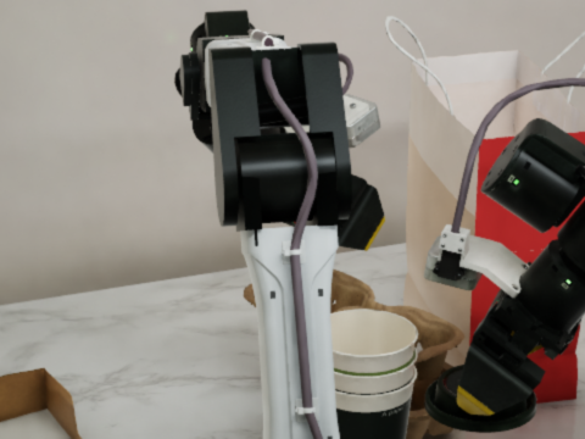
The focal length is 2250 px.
Question: Which is farther out, the surface at (35, 262) or the paper cup at (352, 337)? Answer in JSON.
Answer: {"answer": "surface at (35, 262)"}

Question: Which is farther out, the surface at (126, 66) or the surface at (434, 273)? Answer in JSON.
Answer: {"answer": "surface at (126, 66)"}

Question: Which is farther out, the surface at (507, 32) or the surface at (198, 411)? Answer in JSON.
Answer: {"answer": "surface at (507, 32)"}

Question: What depth would a depth sensor at the camera report for the surface at (118, 196) in meters? Answer in JSON.
Answer: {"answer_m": 2.28}

Question: Compute the depth of the surface at (99, 179) in camera coordinates. In meters, please. Answer in JSON.
Answer: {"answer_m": 2.27}

Question: Give the 3D distance separating the paper cup at (352, 337) and the surface at (35, 262). In meters, please. Answer in JSON.
Answer: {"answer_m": 0.49}

